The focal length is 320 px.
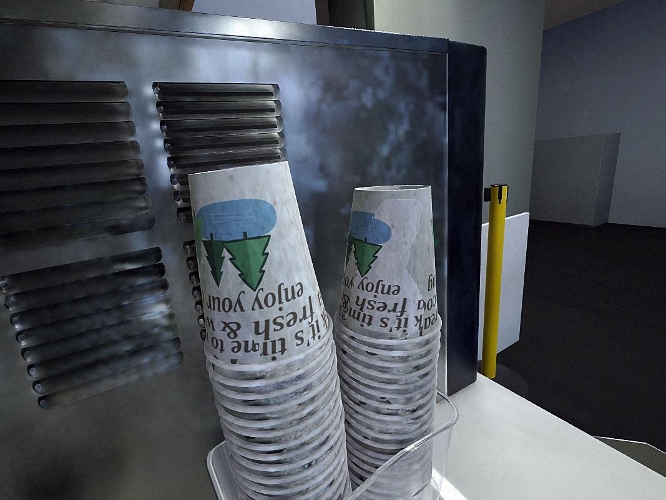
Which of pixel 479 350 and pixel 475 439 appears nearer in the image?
pixel 475 439

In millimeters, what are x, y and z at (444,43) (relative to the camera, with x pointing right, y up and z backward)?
(118, 219, -352)

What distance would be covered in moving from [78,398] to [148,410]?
5.1 cm

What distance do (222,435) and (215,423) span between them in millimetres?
16

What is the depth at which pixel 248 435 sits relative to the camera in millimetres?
197

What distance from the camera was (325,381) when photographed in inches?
8.24

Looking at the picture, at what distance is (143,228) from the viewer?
0.23m

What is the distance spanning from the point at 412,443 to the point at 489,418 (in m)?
0.21

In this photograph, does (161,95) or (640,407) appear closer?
(161,95)

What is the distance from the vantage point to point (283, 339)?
0.19 meters

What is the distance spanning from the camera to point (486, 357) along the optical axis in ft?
5.51

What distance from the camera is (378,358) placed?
0.25 m

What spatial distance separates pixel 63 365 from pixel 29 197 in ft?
0.39

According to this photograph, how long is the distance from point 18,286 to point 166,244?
9.4cm

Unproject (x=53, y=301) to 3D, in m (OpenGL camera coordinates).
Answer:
(-0.192, -0.035, -0.208)

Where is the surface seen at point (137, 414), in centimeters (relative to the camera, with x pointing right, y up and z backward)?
(-15.7, -13.2, -24.9)

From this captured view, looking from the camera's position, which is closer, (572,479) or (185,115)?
(185,115)

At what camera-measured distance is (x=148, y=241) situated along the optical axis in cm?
23.3

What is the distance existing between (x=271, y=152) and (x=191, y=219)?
3.46 inches

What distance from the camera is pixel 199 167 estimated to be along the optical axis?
0.802 ft

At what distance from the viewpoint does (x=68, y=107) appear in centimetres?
19.9

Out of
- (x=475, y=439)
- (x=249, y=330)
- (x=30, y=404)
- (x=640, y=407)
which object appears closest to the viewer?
(x=249, y=330)

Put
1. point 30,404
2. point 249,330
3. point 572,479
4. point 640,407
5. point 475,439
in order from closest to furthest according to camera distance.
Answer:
point 249,330
point 30,404
point 572,479
point 475,439
point 640,407
